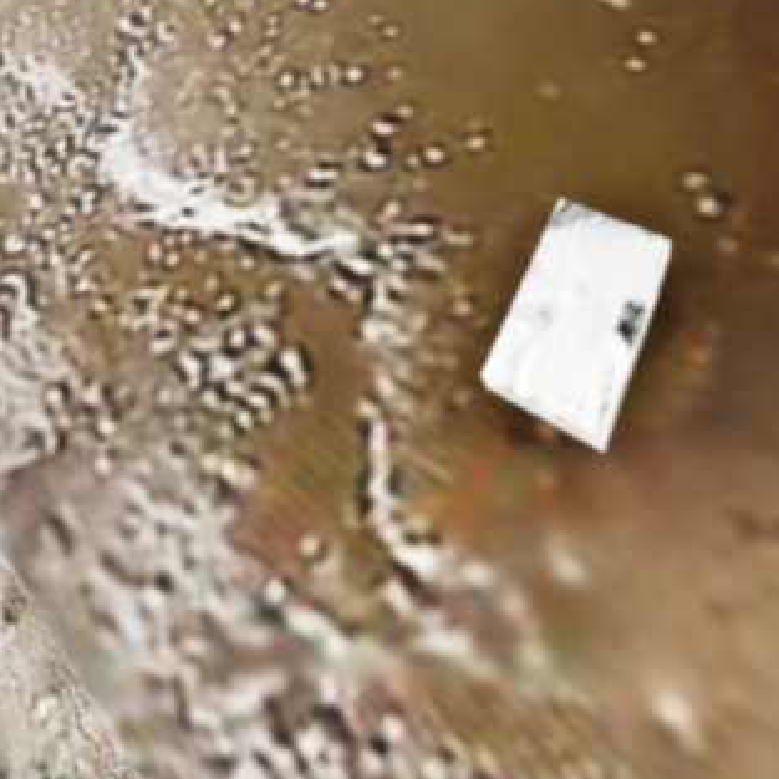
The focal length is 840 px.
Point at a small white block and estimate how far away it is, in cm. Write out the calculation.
Location: (573, 279)
Edge pixels: (540, 417), (626, 224)
Size in pixels = √((626 − 540)² + (417 − 224)²) = 211 px
True size ≈ 3.4 cm
Depth = focal length × true size / size in pixels = 840 × 3.4 / 211 = 13.5 cm
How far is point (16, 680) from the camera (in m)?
0.14
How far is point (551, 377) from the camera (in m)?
0.13
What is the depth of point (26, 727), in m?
0.14
